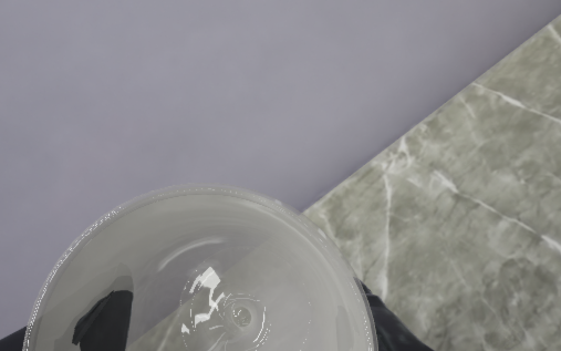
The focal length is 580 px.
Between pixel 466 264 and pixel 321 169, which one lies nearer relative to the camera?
pixel 466 264

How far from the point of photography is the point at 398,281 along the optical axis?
1.563 feet

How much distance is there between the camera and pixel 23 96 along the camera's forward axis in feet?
1.28

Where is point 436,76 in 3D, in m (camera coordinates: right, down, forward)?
(0.145, -0.092, 0.543)

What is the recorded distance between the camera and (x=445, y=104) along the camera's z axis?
564 mm

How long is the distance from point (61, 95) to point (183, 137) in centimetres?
10.0

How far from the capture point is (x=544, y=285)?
424 mm

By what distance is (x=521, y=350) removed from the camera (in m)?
0.41

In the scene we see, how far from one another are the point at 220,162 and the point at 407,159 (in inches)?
6.98

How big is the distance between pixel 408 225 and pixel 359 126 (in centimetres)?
10.1

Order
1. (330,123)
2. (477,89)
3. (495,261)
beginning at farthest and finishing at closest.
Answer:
(477,89)
(330,123)
(495,261)

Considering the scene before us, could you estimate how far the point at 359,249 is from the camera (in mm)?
511

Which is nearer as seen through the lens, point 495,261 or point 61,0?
point 61,0

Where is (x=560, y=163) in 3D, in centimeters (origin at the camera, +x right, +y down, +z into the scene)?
(22.6, -1.0, 47.5)

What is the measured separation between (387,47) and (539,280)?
221mm

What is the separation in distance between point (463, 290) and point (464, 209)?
0.07 meters

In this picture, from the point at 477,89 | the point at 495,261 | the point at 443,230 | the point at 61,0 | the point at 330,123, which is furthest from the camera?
the point at 477,89

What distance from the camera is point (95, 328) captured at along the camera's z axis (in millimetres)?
114

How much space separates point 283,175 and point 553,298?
9.38 inches

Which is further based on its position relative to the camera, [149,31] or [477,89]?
[477,89]

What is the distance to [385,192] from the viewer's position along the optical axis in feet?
1.75

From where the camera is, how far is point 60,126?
16.33 inches

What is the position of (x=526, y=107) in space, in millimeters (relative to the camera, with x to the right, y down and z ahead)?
(219, -60, 521)
